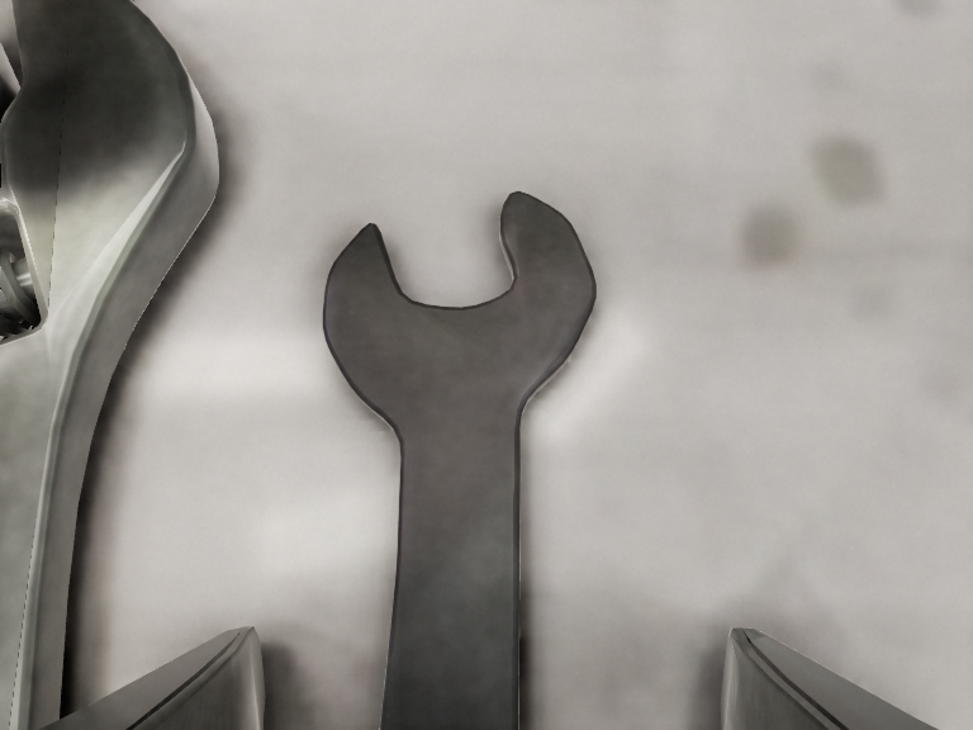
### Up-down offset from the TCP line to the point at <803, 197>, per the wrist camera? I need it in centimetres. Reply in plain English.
The end-effector-frame vertical offset from the gripper line to the point at <803, 197> comes out to 4.9 cm up.

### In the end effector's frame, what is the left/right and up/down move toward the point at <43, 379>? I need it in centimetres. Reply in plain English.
Aligning the claw with the point at <43, 379> in the gripper frame takes 5.1 cm left and 3.2 cm up.

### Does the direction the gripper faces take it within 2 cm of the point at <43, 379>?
No

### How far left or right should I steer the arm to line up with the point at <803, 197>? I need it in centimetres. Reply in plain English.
Lining my fingers up with the point at <803, 197> takes a sideways move of 4.4 cm right.

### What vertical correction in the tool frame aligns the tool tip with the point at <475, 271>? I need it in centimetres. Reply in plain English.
In the gripper's frame, the point at <475, 271> sits relative to its pointing line, up or down, at 4.0 cm up.

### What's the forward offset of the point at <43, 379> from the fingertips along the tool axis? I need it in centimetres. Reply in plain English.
In the pointing direction, the distance still to close between the jaws and the point at <43, 379> is 1.2 cm.

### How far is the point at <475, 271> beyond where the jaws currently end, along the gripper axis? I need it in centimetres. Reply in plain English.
The forward offset of the point at <475, 271> from the gripper's fingertips along the approach axis is 3.3 cm.

